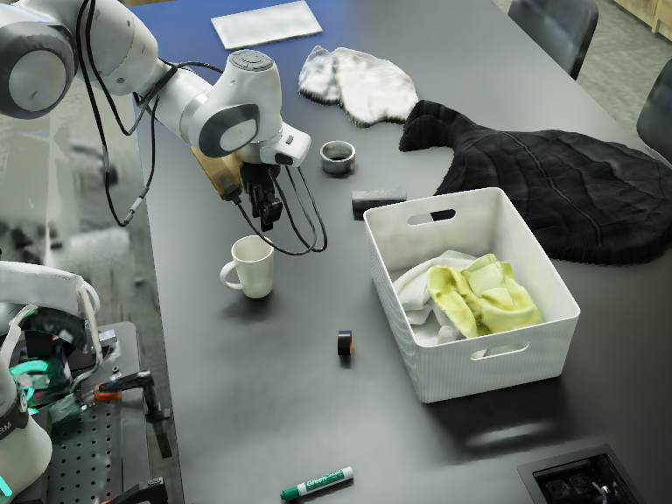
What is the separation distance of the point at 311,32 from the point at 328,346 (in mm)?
1341

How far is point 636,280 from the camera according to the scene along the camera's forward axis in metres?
1.621

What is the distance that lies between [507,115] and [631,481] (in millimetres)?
1127

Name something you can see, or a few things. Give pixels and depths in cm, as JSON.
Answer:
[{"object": "white rag", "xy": [313, 86], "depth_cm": 221.0}, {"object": "white basket", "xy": [407, 248], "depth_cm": 163.9}, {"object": "green marker", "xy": [313, 485], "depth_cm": 126.4}, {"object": "white cloth", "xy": [375, 95], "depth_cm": 213.3}, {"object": "white mug", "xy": [251, 276], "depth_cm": 157.0}]

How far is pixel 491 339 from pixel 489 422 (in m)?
0.163

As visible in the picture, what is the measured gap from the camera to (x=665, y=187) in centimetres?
176.3

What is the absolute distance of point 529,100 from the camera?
7.153 feet

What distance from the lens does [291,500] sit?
4.150ft

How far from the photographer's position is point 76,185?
321.1cm

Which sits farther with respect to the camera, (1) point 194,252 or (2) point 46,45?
(1) point 194,252

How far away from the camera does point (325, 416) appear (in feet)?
4.556

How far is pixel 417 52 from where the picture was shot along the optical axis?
2.417 meters

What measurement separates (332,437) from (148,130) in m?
1.120

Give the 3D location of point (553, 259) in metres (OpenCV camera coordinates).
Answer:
(0.457, 0.016, 1.679)

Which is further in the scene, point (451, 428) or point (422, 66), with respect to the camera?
point (422, 66)

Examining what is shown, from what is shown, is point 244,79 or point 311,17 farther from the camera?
point 311,17

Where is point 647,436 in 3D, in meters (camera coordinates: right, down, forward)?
(0.519, 0.307, 1.333)

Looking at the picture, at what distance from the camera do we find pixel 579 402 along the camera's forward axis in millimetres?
1390
